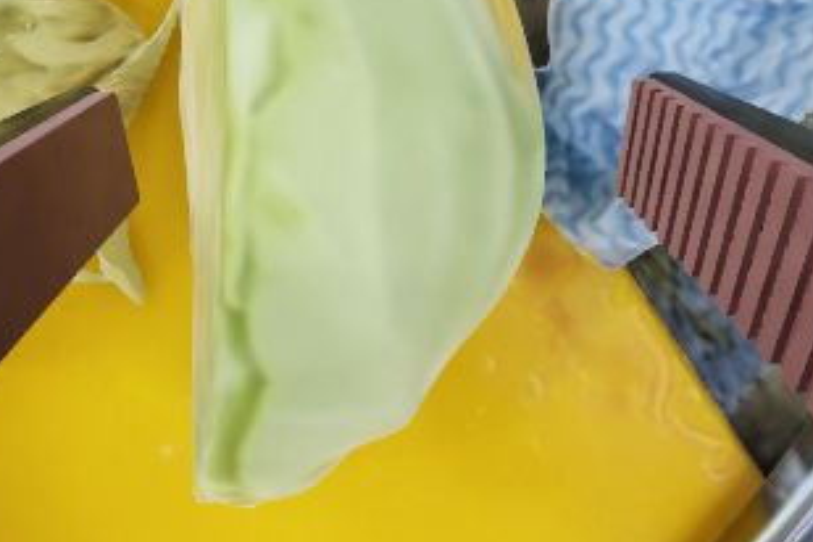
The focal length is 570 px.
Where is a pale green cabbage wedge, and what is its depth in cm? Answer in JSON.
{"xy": [332, 53], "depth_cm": 7.6}
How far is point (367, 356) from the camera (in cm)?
8.8
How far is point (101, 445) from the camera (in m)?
0.18
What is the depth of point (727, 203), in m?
0.07
